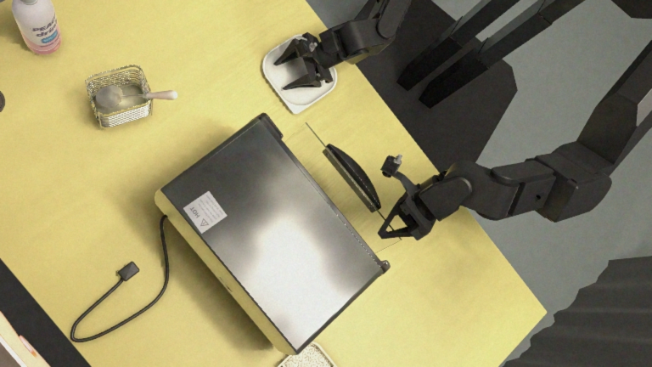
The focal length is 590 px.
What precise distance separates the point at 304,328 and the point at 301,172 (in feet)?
0.87

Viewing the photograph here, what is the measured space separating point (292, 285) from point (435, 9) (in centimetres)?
137.3

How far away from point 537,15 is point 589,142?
0.40 meters

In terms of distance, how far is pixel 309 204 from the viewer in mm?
1021

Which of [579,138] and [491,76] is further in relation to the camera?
[491,76]

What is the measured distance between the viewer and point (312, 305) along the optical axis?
98.7 centimetres

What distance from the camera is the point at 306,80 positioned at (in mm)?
1210

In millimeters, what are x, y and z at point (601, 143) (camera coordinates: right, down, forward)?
(521, -76, 1114)

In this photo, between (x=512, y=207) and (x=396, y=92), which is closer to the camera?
(x=512, y=207)

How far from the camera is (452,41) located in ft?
5.28

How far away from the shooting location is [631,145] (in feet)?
3.61

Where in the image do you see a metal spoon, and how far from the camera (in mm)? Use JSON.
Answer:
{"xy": [115, 96], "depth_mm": 1107}

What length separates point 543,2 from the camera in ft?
4.54

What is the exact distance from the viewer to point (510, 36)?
1477 mm

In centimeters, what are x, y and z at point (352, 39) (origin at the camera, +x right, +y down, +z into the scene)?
(5.4, -28.8, 117.9)

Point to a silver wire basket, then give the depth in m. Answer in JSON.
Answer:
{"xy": [117, 115], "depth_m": 1.076}

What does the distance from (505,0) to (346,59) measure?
1.546ft

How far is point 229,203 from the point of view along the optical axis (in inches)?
38.54

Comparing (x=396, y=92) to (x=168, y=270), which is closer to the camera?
(x=168, y=270)

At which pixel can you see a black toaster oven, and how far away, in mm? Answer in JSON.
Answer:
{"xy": [244, 205], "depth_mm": 986}
